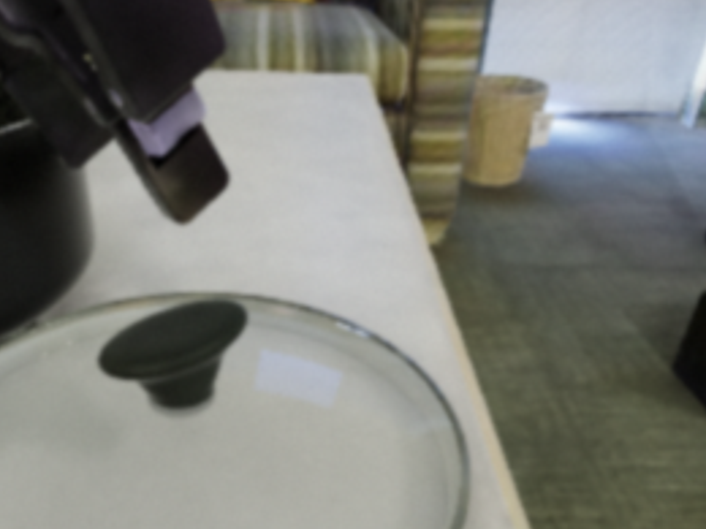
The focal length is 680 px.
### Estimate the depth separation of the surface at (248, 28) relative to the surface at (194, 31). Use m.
1.207

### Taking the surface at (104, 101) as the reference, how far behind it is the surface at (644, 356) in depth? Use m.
1.048

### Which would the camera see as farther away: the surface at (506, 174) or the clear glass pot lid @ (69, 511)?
surface at (506, 174)

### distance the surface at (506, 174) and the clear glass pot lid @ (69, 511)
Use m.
1.825

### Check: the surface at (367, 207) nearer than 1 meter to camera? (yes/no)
yes

